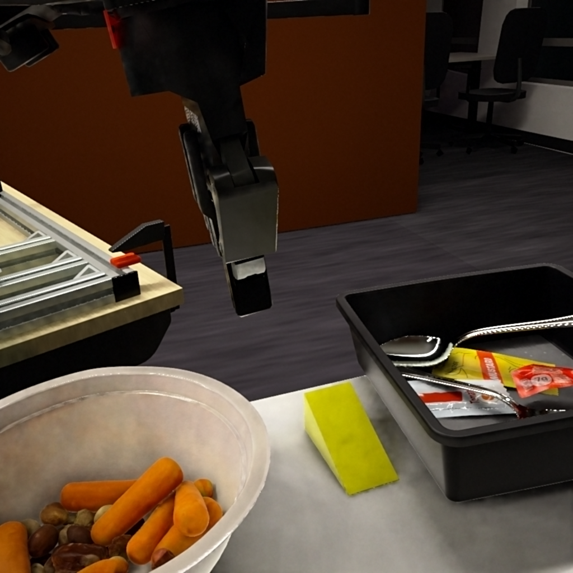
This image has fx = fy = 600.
The vector from the red packet at column 532, row 376 to the metal spoon at column 440, row 349 has a length of 3 in.
From the viewpoint of this photo, the spot at column 276, row 345 is 87 in away.
The Euclidean distance from the baby carrot at column 162, row 479 to the yellow block at column 366, row 465 measures 4 in.
The yellow block at column 366, row 465 lies at roughly 13 in from the camera.
By my estimate, the red packet at column 532, row 376 is 14 in from the camera.
